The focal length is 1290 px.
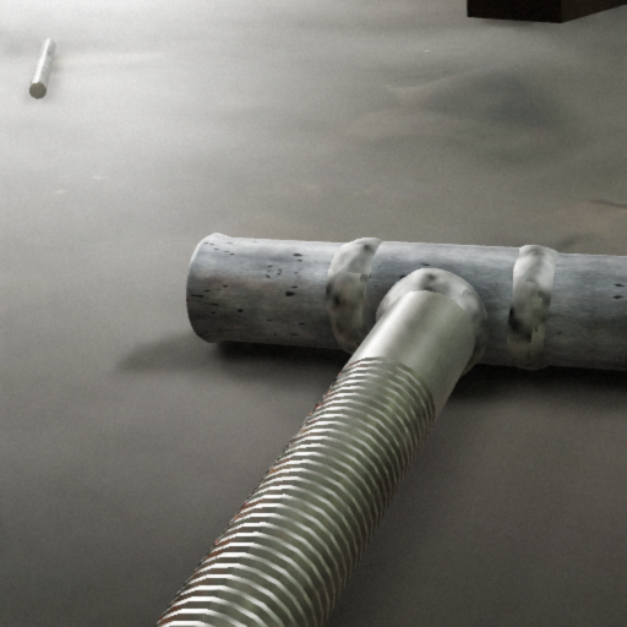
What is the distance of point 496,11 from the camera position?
0.798 m

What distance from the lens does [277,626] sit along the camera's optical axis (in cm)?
19.1

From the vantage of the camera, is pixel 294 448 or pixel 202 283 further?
pixel 202 283

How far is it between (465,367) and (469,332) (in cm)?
1.1

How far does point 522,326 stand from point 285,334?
6.1 centimetres

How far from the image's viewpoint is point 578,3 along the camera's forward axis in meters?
0.778

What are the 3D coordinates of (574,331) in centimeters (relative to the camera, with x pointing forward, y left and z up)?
(29.6, -6.0, -0.4)

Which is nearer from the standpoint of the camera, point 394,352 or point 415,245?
point 394,352

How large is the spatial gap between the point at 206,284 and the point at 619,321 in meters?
0.102

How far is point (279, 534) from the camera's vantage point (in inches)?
8.16

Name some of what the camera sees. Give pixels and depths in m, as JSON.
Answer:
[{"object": "slender silver metal rod", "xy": [42, 75], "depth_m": 0.684}]

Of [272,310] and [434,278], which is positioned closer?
[434,278]

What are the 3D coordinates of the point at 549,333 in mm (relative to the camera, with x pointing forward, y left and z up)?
(298, -54, -5)

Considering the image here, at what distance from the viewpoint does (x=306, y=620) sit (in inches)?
7.80

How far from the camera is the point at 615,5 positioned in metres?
0.808

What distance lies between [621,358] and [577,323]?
0.043 ft

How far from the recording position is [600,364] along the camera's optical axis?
300mm

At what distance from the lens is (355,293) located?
1.020 feet
